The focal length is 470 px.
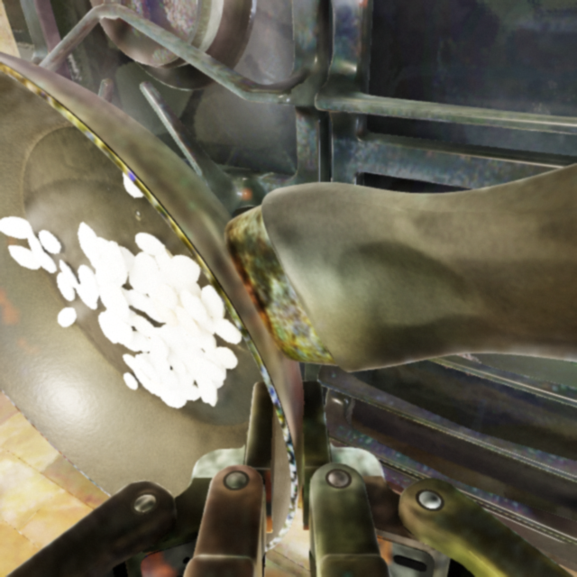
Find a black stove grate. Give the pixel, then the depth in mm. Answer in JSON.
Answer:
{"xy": [350, 32], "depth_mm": 219}

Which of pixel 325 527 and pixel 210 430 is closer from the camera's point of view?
pixel 325 527

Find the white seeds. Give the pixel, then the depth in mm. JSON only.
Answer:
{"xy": [178, 283], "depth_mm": 169}

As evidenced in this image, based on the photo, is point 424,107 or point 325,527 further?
point 424,107

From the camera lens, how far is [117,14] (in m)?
0.246

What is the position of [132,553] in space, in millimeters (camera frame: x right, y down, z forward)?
(-30, 51, 91)

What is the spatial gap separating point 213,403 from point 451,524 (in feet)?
0.414

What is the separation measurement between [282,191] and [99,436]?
205mm

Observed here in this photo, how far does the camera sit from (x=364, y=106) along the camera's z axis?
0.204 m

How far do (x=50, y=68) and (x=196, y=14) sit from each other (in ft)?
0.364

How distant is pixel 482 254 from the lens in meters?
0.056

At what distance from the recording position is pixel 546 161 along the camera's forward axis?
0.206 m

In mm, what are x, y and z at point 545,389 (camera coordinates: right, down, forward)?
(127, 50, 231)

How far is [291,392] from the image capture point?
0.381ft

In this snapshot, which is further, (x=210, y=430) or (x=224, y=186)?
(x=224, y=186)

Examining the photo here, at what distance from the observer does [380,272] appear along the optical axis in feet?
0.247

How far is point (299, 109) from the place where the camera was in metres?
0.250

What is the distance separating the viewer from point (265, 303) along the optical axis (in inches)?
4.05

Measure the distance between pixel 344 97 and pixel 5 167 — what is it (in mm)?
147
